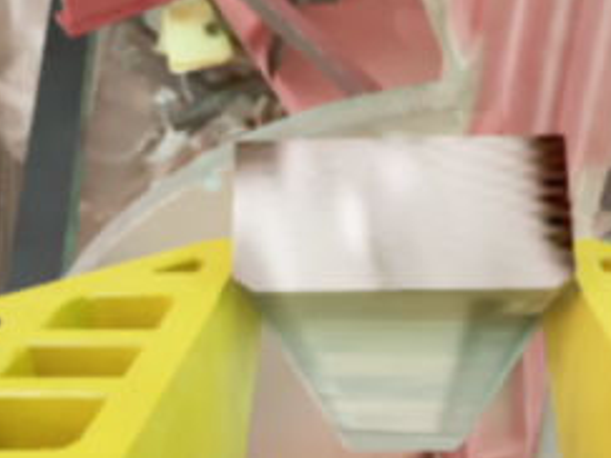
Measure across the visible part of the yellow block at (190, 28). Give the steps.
Physical size ≈ 7.7 cm
Edges: (186, 5), (198, 67)
Size in pixels = √((198 − 186)² + (67 − 5)²) = 63 px
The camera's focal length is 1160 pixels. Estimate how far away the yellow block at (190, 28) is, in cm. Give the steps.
Distance = focal length × physical size ÷ size in pixels = 1160 × 7.7 ÷ 63 = 141.8 cm
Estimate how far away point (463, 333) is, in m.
0.144
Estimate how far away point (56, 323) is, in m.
0.112
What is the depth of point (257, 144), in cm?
12.4
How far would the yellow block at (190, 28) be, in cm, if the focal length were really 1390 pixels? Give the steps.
Distance = focal length × physical size ÷ size in pixels = 1390 × 7.7 ÷ 63 = 169.9 cm
